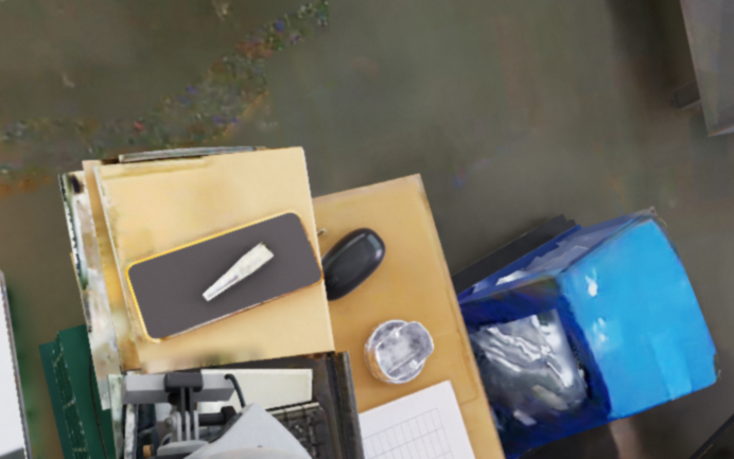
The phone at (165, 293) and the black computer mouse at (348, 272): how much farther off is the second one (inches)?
9.5
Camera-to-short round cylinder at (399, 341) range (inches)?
42.7
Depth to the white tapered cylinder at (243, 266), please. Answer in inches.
32.3
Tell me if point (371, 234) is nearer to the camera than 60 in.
Yes
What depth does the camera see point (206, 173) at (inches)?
33.7
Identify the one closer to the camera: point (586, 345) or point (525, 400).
point (586, 345)
